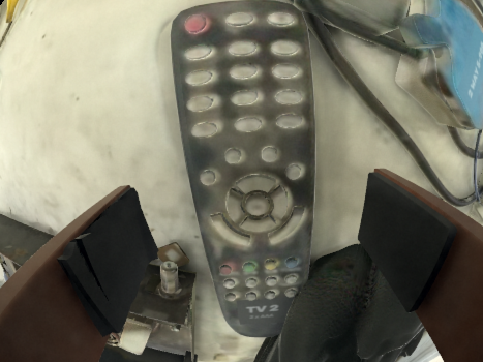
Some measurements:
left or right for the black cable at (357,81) right
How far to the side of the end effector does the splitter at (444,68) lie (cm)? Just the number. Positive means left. -8.3
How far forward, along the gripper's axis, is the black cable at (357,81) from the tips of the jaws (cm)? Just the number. 3.4
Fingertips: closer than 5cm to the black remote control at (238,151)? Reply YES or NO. YES.
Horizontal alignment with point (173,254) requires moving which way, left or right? left
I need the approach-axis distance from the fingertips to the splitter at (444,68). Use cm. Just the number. 1.3
